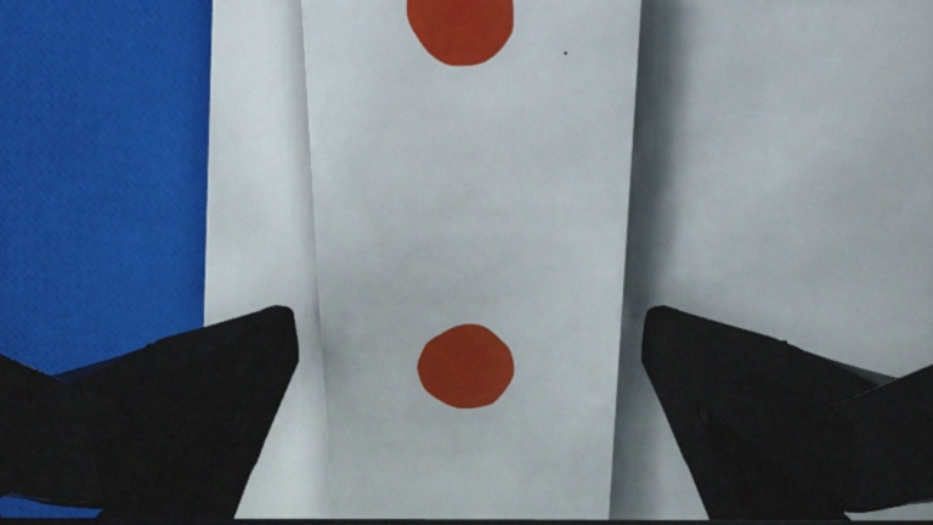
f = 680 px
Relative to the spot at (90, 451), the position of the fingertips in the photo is higher.
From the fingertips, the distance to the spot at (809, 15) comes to 89 mm.
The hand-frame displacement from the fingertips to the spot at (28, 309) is 103 mm left, 1 mm up and 29 mm forward.
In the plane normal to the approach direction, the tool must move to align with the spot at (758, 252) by 57 mm right and 19 mm up.
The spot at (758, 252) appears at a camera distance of 136 mm.
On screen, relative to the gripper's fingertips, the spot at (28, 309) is higher.
